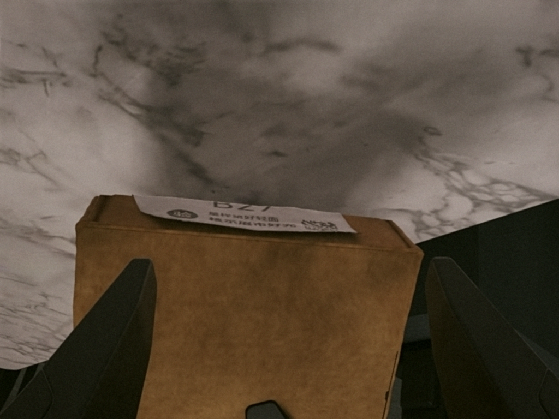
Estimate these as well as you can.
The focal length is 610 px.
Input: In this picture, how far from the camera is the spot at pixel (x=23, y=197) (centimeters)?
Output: 36.1 cm or so.
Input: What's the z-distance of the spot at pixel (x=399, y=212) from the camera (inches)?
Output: 12.1 in.
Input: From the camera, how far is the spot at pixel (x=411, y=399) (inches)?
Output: About 16.7 in from the camera.
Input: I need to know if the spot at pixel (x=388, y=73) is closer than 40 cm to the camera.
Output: Yes
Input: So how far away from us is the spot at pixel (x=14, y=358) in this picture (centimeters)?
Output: I'd estimate 69.3 cm.
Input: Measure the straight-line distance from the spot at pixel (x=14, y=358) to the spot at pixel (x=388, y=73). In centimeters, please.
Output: Straight line: 61.7 cm.
